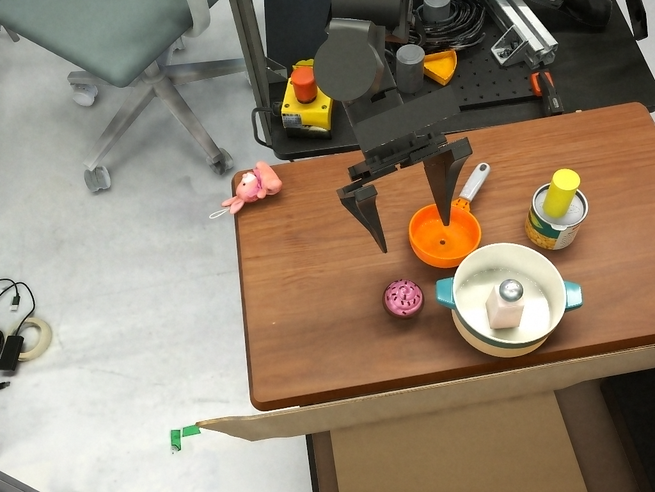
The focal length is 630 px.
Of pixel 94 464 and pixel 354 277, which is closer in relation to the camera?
pixel 354 277

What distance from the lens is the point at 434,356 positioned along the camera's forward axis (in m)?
0.743

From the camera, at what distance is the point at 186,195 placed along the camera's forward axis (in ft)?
5.986

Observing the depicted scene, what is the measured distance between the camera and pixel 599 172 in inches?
33.42

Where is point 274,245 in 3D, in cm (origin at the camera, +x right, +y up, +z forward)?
(-7.0, 0.0, 83.8)

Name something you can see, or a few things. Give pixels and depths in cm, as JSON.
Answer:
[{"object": "brown cardboard", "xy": [477, 446], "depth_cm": 80.4}, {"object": "chair", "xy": [78, 27], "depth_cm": 150.0}, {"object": "grey cylinder", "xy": [406, 81], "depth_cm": 97.2}, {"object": "salt shaker", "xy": [509, 300], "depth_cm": 69.0}, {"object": "yellow cylinder", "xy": [554, 196], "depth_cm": 73.0}, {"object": "pink cupcake", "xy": [402, 303], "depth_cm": 73.0}]

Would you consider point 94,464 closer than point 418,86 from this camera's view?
No

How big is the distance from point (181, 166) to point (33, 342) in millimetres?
633

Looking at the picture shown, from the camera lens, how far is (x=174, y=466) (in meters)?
1.447

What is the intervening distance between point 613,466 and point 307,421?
1.311 ft

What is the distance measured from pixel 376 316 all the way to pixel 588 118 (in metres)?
0.427

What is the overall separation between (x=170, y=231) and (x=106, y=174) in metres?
0.276

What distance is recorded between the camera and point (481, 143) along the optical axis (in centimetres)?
89.0

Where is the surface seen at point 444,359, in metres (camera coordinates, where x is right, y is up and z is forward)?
(0.137, -0.133, 0.740)

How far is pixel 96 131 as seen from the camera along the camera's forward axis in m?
1.978

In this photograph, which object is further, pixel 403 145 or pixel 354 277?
pixel 354 277

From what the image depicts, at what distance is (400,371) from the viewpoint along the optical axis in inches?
29.05

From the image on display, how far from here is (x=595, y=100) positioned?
968mm
